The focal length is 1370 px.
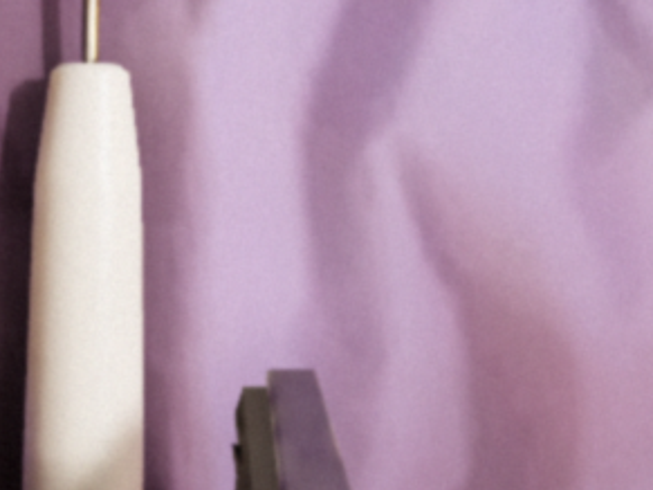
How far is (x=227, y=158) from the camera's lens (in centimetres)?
13.0

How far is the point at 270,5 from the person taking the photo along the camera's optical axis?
0.13m

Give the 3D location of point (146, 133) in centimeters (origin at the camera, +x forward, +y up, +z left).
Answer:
(12.8, 1.0, 1.7)

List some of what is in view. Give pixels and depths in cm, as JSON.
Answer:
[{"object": "white handled seam ripper", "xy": [75, 351], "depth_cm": 11.6}]

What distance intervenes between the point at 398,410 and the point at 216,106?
0.04m

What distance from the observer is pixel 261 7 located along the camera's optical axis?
5.21 inches

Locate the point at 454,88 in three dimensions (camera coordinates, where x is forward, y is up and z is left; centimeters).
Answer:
(14.2, 1.6, -1.3)

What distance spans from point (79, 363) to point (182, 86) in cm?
2.9

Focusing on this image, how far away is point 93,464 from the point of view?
0.384 feet

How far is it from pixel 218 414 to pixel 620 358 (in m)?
0.05

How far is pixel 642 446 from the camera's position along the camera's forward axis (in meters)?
0.15

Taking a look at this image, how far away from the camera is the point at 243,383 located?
13.1 centimetres

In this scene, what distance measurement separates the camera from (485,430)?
0.14 m

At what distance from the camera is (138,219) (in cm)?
12.0
